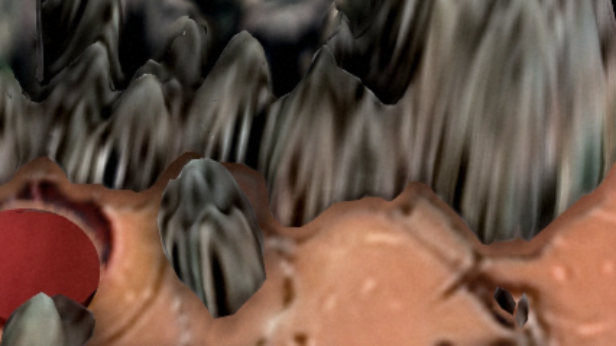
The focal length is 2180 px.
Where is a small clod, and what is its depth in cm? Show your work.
Location: (193, 210)
Edge pixels: (178, 176), (247, 299)
Size in pixels = √((247 - 178)² + (299 - 176)²) = 141 px
True size ≈ 2.2 cm
Depth = focal length · true size / size in pixels = 2180 · 2.2 / 141 = 34.0 cm
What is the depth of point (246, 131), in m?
0.356
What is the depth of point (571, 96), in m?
0.346
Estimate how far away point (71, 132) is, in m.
0.357
